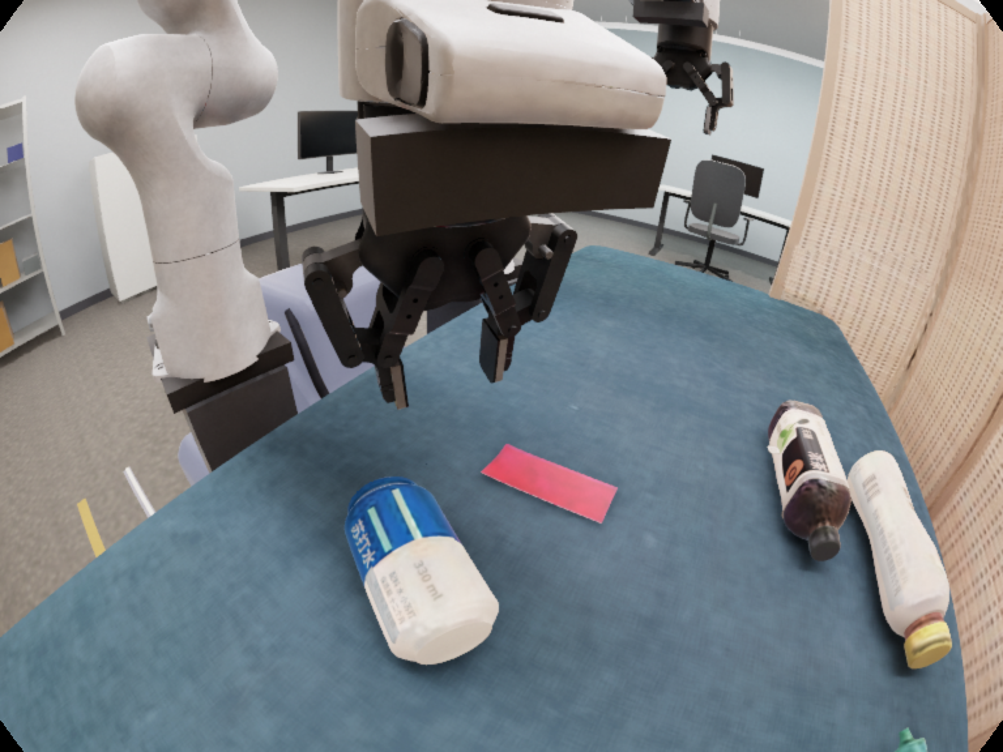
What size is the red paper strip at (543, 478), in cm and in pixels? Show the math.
Actual size ≈ 10.8 cm
Opposite edges: (494, 459), (609, 505)
Apparent size = √((609 - 494)² + (505 - 459)²) = 124 px
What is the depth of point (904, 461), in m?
0.380
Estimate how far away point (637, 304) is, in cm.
73.5
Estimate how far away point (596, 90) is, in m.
0.079
